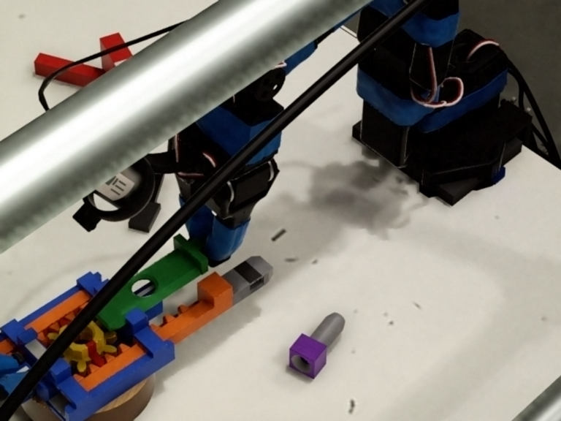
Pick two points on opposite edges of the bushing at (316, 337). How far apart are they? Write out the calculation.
Real span ≈ 4.5 cm
Edge pixels: (299, 371), (329, 314)
Span in pixels = √((329 - 299)² + (371 - 314)²) = 64 px
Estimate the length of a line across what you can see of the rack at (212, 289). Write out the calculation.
Real span ≈ 2.7 cm
Edge pixels: (200, 280), (221, 313)
Span in pixels = √((221 - 200)² + (313 - 280)²) = 39 px
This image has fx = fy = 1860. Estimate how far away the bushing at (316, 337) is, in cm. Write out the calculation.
Distance = focal length × real span / span in pixels = 1860 × 4.5 / 64 = 130.8 cm
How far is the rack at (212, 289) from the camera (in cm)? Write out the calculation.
Distance = focal length × real span / span in pixels = 1860 × 2.7 / 39 = 128.8 cm
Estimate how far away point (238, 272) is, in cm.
125.3
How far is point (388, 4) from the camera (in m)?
1.245
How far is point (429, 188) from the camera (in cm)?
135.4
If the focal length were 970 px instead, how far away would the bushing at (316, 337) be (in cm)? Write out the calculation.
Distance = focal length × real span / span in pixels = 970 × 4.5 / 64 = 68.2 cm
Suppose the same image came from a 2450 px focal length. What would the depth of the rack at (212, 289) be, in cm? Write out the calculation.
Distance = focal length × real span / span in pixels = 2450 × 2.7 / 39 = 169.6 cm
